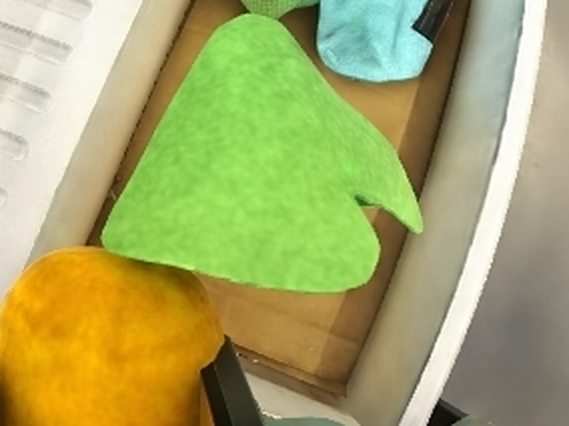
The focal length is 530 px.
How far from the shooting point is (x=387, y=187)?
8.8 centimetres

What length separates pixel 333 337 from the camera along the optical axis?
10.17 inches

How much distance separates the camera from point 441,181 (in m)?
0.250

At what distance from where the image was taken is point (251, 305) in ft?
0.842

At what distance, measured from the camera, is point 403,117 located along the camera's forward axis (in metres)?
0.271

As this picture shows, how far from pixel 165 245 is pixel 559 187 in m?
0.927

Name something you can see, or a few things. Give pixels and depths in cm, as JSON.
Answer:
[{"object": "toy carrot", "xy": [283, 137], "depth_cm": 7.7}]

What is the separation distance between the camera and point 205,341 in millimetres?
78

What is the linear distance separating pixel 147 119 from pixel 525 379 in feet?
2.657

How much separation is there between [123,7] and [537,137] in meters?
0.840

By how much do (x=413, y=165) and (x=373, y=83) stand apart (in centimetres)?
4.7

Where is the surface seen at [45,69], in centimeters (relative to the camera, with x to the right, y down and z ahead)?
(-8.0, -4.9, 16.2)

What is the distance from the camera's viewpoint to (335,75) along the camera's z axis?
26.8cm

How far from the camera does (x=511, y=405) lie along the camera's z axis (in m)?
0.815

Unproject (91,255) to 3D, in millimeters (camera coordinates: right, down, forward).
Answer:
(-29, 7, 76)
